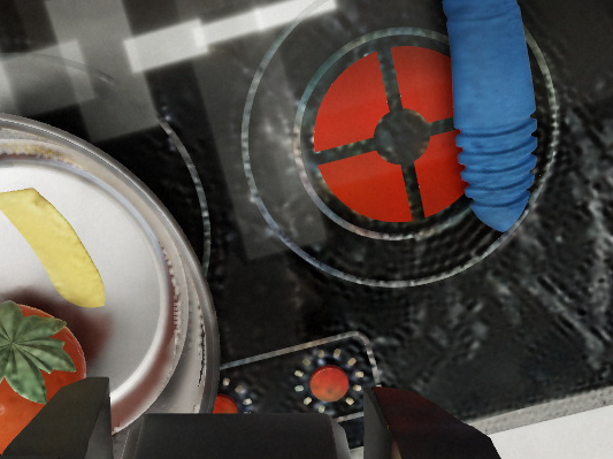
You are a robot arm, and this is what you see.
Would the hand remain short of the blue handled spoon at (482, 39) following a 38 mm forward move along its axis? Yes
Estimate the left/right move needed to align the gripper with the spot at (9, 414). Left 59 mm
How far does the arm still need to advance before the fingertips are even with the spot at (9, 414)? About 21 mm
Gripper-to-blue handled spoon at (482, 39) alignment offset, please. Right 62 mm; up 77 mm
What's the forward offset of the spot at (245, 125) from the fingertips along the tool axis? About 70 mm
Is the spot at (245, 125) left or right of the gripper, and by how much? Right 1 mm
